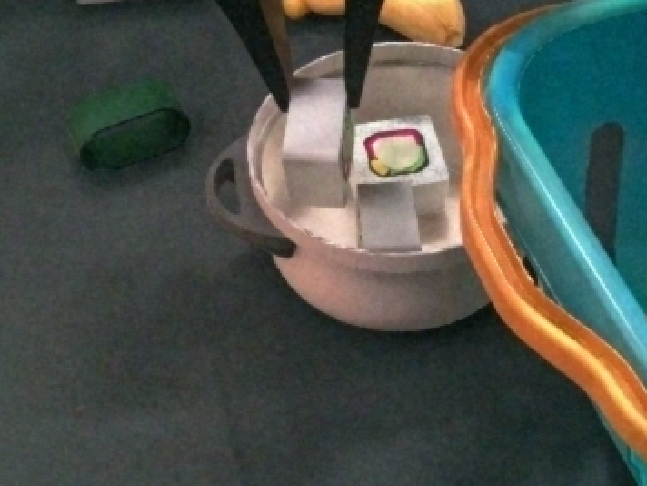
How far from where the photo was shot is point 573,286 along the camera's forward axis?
1.167ft

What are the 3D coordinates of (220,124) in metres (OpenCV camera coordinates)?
(-0.047, -0.054, 0.572)

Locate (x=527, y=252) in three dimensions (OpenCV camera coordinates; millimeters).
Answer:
(61, 3, 380)

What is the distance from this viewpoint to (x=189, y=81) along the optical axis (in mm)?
593

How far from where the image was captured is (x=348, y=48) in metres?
0.448

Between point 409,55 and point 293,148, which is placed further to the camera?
point 409,55

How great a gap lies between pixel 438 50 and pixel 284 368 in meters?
0.145

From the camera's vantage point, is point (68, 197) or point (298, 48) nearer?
point (68, 197)

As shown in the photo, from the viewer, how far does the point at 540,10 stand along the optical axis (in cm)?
42.5

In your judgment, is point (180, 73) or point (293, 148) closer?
point (293, 148)

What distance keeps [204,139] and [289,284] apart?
0.313 ft

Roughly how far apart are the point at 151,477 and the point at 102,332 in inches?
2.83

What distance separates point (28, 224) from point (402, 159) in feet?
0.540

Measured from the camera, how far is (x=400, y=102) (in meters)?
0.534

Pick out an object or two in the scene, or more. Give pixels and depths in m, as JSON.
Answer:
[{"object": "green toy seaweed", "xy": [144, 135], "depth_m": 0.567}, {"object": "white toy sushi", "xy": [320, 111], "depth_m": 0.462}]

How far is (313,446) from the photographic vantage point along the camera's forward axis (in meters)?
0.458

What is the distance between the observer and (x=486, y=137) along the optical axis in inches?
15.39

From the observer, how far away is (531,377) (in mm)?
475
